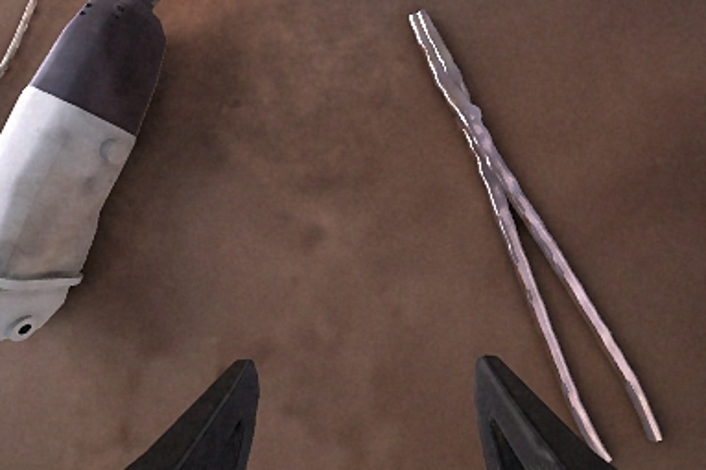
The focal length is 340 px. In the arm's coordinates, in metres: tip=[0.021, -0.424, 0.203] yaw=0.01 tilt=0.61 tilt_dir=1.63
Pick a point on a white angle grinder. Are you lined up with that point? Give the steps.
White angle grinder: at (48, 229)
Where the gripper would land if it went straight down: (369, 300)
Error right in the image ≈ -0.210 m
Error up in the image ≈ 0.055 m
Image right, in the arm's axes = (cos(yaw), sin(yaw)) = (cos(0.01), sin(0.01)) = (1.000, 0.010)
Image up, in the arm's axes = (-sin(yaw), cos(yaw)) = (-0.010, 1.000)
Move = error right · image right + error up · image up = -0.210 · (1.000, 0.010) + 0.055 · (-0.010, 1.000) = (-0.211, 0.053) m
Target = tip + move = (0.021, -0.424) + (-0.211, 0.053) = (-0.190, -0.371) m
Length of the move = √((-0.211)² + 0.053²) = 0.218 m
Lined up (within 0.02 m)? 0.218 ≥ 0.02, so no
